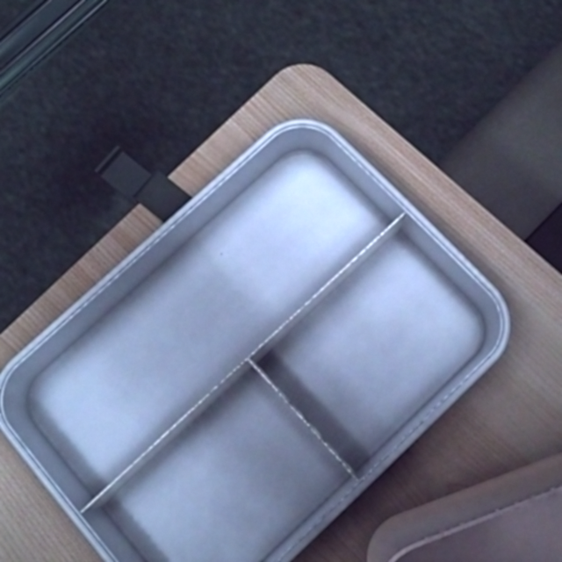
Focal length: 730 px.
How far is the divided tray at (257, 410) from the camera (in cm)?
34.7
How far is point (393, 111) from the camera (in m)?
1.06
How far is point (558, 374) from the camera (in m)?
0.36
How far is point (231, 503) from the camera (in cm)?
35.5
